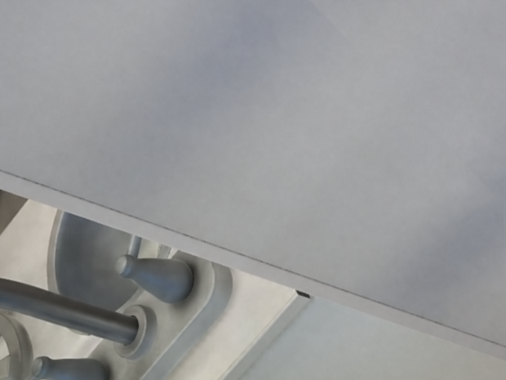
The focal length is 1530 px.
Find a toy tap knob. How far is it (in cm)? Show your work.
Location: (151, 274)
Endpoints: (125, 254), (190, 291)
Size in the image = √((190 − 125)² + (291 − 254)²) = 75 px
Physical size ≈ 5.1 cm
Distance = focal length × physical size ÷ size in the image = 1530 × 5.1 ÷ 75 = 104.0 cm
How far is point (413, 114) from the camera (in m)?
0.887
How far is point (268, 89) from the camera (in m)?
0.837
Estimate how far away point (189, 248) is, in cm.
89.6
